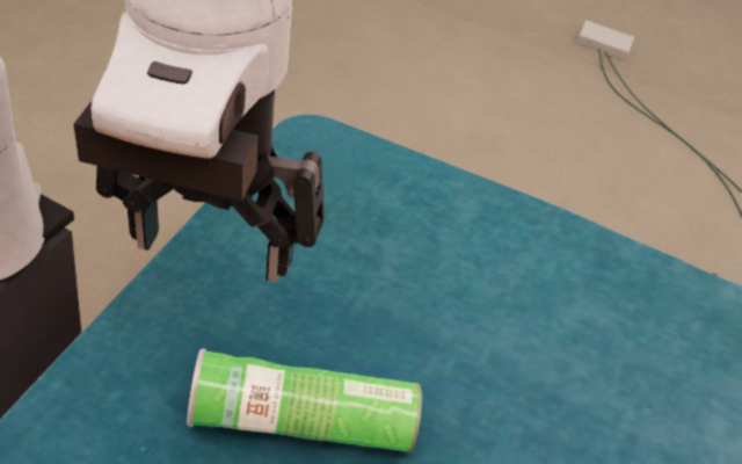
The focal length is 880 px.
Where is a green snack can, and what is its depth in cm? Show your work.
Position in the image: (284, 408)
Opposite edges: (197, 387), (419, 419)
Size in pixels = √((419 - 197)² + (419 - 387)²) = 224 px
Actual size ≈ 20.0 cm
Distance = focal length × actual size / size in pixels = 880 × 20.0 / 224 = 78.6 cm
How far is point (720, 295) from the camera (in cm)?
105.8
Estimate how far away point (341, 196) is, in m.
1.066
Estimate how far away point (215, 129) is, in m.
0.426
